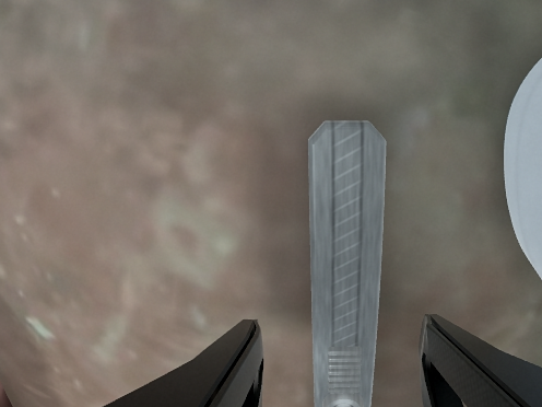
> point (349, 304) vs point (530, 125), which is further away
point (349, 304)
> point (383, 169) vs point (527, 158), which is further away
point (383, 169)
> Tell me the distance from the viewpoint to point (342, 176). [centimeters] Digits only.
11
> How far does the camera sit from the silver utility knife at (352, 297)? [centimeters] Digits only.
12
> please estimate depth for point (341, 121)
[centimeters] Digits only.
11
